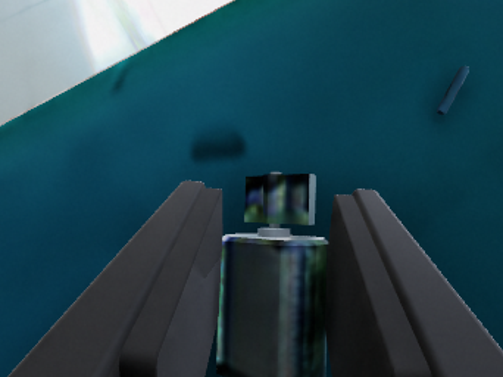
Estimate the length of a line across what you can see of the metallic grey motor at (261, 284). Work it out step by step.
Actual span ≈ 1.8 cm
Edge pixels: (220, 284), (326, 285)
Span in the image = √((326 - 220)² + (285 - 284)²) = 106 px
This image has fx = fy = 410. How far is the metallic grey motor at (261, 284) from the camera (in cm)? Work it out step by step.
Depth = focal length × actual span / span in the image = 410 × 1.8 / 106 = 7.0 cm
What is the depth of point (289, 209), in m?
0.073
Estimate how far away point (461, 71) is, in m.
0.115
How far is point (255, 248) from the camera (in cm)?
6.9
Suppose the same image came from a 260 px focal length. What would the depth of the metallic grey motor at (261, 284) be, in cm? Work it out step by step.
Depth = focal length × actual span / span in the image = 260 × 1.8 / 106 = 4.4 cm
